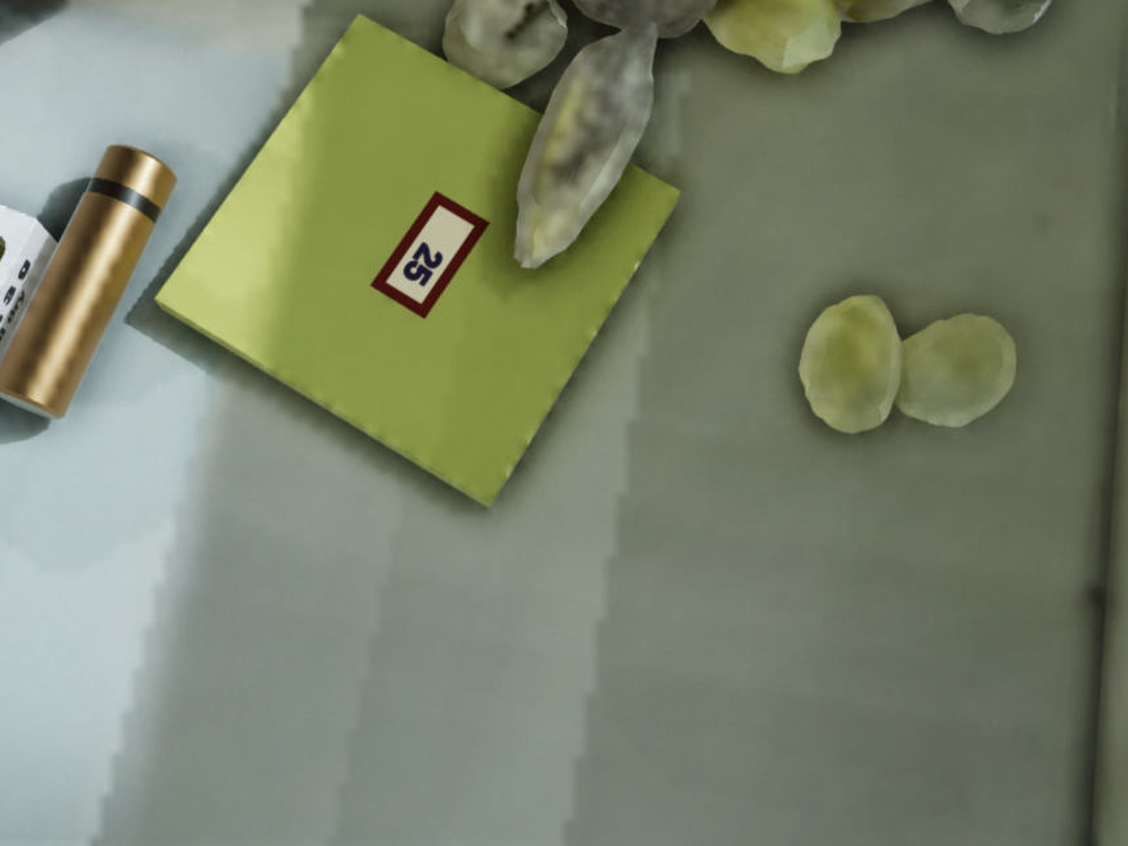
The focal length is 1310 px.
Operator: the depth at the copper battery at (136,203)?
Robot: The estimated depth of the copper battery at (136,203) from the camera is 247 mm.
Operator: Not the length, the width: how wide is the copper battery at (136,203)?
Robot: The real width of the copper battery at (136,203) is roughly 15 mm.
